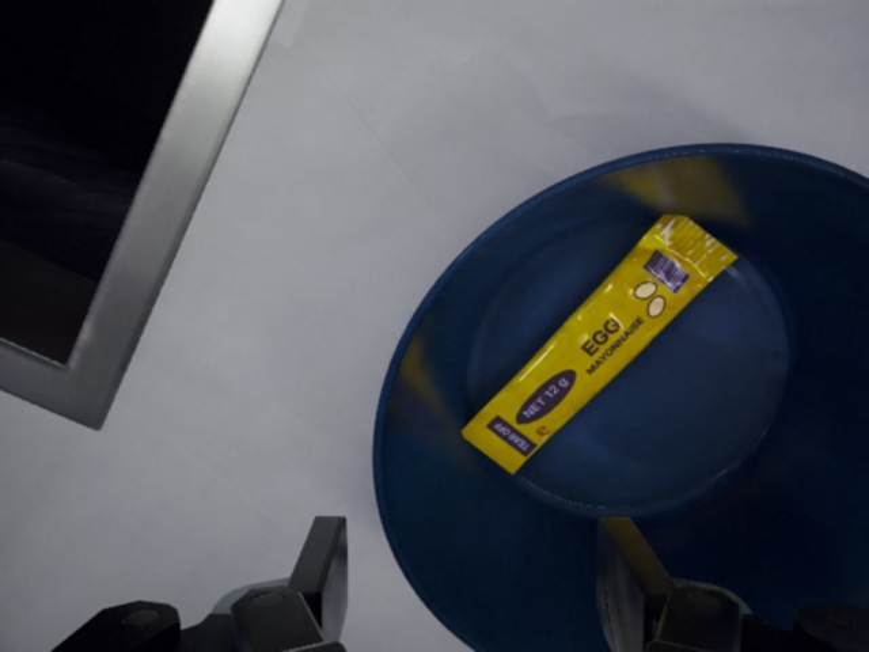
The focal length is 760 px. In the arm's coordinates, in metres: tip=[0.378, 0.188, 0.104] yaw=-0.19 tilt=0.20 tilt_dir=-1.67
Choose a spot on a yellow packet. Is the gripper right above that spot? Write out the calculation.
Yellow packet: at (632, 291)
Going straight down, the gripper lands at: (452, 389)
Gap right in the image ≈ 0.060 m
Gap up in the image ≈ 0.034 m
Image right, in the arm's axes = (cos(yaw), sin(yaw)) = (cos(-0.19), sin(-0.19)) = (0.982, -0.189)
Image up, in the arm's axes = (-sin(yaw), cos(yaw)) = (0.189, 0.982)
Move = gap right × image right + gap up × image up = 0.060 × (0.982, -0.189) + 0.034 × (0.189, 0.982) = (0.065, 0.022) m
Target = tip + move = (0.378, 0.188) + (0.065, 0.022) = (0.443, 0.210) m
Length of the move = √(0.065² + 0.022²) = 0.069 m
Lined up (within 0.02 m)? 0.069 ≥ 0.02, so no
